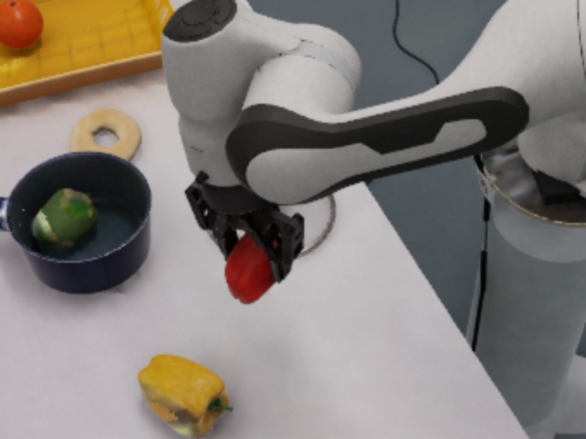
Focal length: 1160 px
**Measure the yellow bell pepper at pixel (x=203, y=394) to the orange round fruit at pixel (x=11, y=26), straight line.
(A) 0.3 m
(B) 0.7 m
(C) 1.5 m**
(B)

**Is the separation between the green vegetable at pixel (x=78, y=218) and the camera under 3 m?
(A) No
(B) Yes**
(B)

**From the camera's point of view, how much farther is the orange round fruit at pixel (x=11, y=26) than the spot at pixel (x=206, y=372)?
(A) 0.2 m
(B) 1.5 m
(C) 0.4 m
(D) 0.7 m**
(C)

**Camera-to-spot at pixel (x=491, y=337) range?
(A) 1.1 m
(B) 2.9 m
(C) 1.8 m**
(C)

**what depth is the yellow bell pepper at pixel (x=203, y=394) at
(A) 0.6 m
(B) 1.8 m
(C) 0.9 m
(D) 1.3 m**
(D)

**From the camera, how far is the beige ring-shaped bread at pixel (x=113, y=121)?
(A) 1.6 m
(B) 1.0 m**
(A)

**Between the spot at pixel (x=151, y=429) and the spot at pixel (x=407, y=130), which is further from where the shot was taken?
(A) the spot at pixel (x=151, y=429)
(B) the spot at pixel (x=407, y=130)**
(A)

